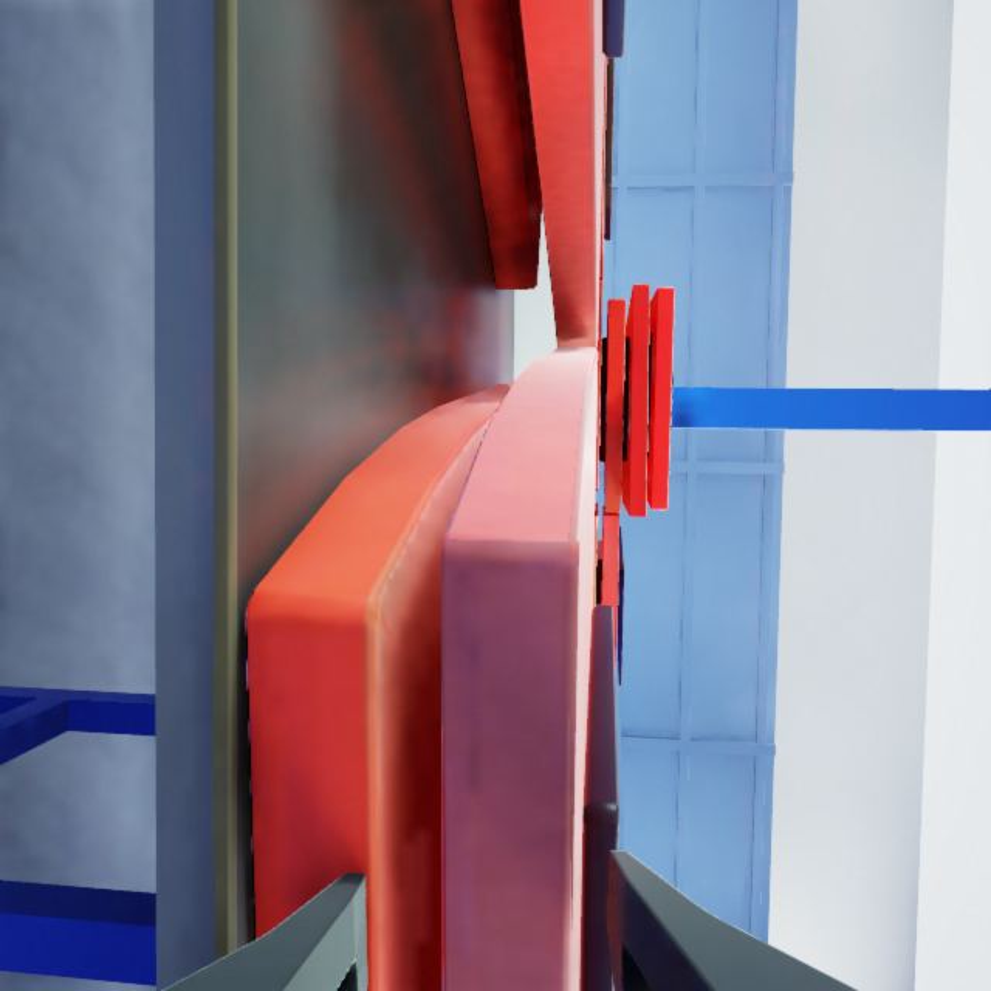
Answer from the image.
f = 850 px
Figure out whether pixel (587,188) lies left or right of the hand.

right

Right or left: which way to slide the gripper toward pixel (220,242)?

left

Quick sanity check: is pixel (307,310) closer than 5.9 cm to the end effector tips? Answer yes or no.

no

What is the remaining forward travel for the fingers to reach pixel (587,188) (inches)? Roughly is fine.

8

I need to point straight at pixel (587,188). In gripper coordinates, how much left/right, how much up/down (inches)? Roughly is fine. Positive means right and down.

(1, -5)

